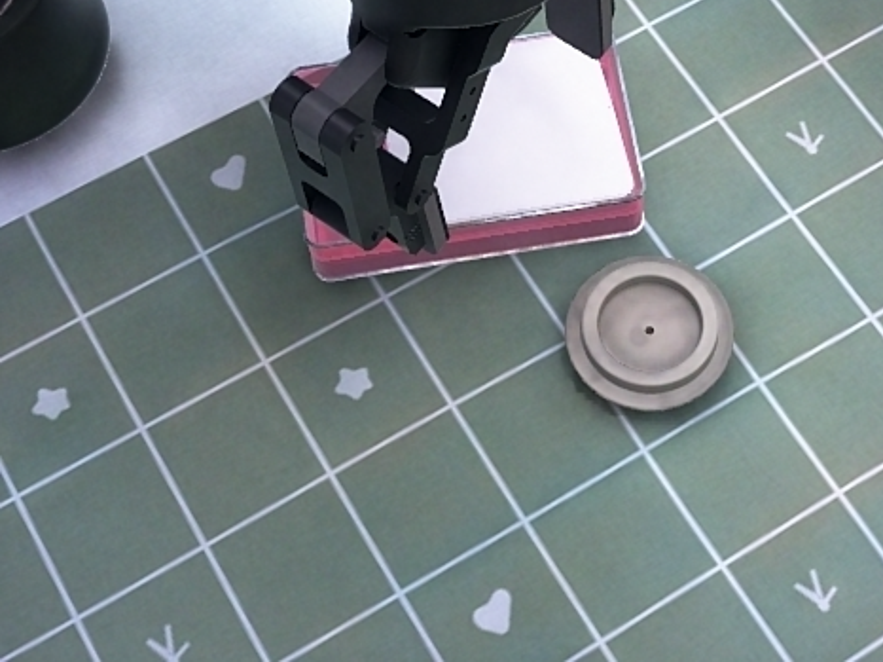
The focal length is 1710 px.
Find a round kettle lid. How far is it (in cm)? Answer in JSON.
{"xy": [645, 310], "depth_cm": 61.3}
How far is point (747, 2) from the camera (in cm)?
68.8
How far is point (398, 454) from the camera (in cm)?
60.1
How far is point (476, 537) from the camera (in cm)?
58.8
